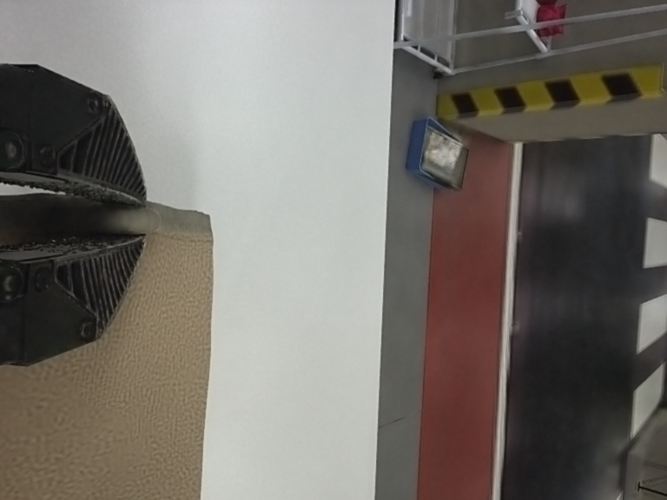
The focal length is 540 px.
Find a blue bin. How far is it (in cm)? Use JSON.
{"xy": [438, 161], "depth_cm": 206.8}
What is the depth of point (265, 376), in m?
0.452
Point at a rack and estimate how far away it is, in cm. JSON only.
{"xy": [429, 31], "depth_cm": 197.9}
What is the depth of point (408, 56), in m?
2.031
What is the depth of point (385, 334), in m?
2.022
